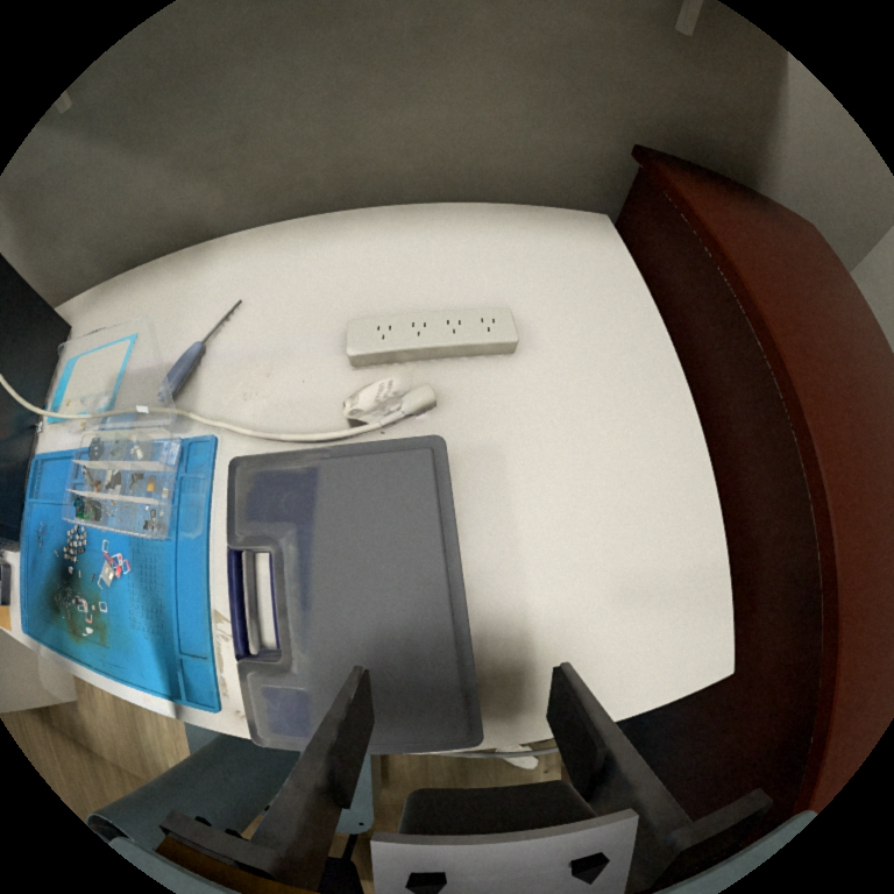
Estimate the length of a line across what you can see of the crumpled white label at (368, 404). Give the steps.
Physical size ~ 7.1 cm
Endpoints: (344, 415), (409, 387)
Size in the image = sqrt((409 - 344)**2 + (415 - 387)**2) = 71 px
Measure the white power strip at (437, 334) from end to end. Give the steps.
Physical size ~ 17.7 cm
Endpoints: (346, 343), (516, 328)
Size in the image = sqrt((516 - 346)**2 + (343 - 328)**2) = 171 px
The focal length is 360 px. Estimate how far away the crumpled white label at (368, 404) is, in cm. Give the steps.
Distance from the camera = focal length * physical size / size in the image = 360 * 7.1 / 71 = 36.0 cm
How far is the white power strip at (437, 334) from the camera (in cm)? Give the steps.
Distance from the camera = focal length * physical size / size in the image = 360 * 17.7 / 171 = 37.3 cm
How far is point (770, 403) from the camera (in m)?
0.265
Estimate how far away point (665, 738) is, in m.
0.377
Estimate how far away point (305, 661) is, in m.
0.221
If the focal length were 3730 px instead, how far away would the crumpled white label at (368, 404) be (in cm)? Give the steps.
Distance from the camera = focal length * physical size / size in the image = 3730 * 7.1 / 71 = 373.0 cm
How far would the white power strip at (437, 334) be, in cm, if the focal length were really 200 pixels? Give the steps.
Distance from the camera = focal length * physical size / size in the image = 200 * 17.7 / 171 = 20.7 cm
